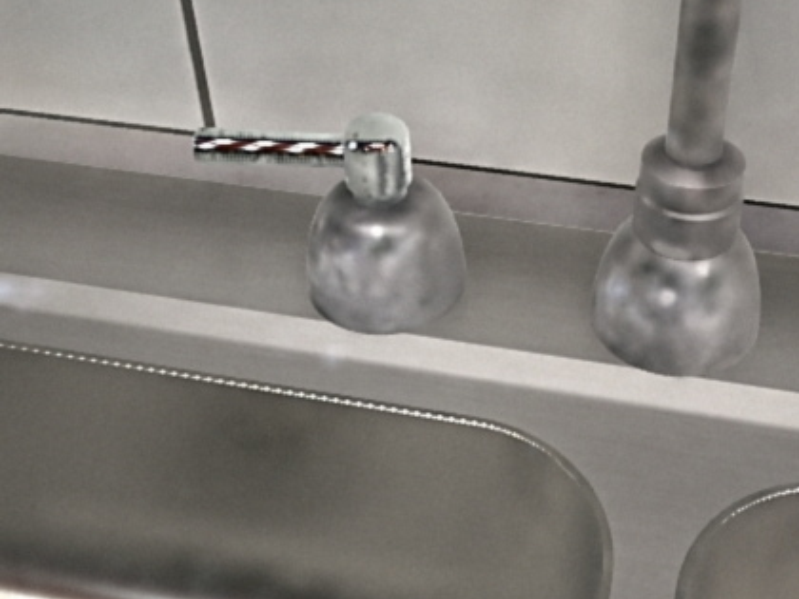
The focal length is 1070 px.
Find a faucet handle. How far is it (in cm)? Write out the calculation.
Position in the image: (385, 183)
Opposite edges: (194, 159), (410, 159)
Apparent size = 410 - 194 = 216 px
Actual size ≈ 7.1 cm
Distance from the camera = focal length × actual size / apparent size = 1070 × 7.1 / 216 = 35.2 cm
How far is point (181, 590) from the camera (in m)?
0.417
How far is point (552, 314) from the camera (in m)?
0.371
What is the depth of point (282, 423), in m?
0.362
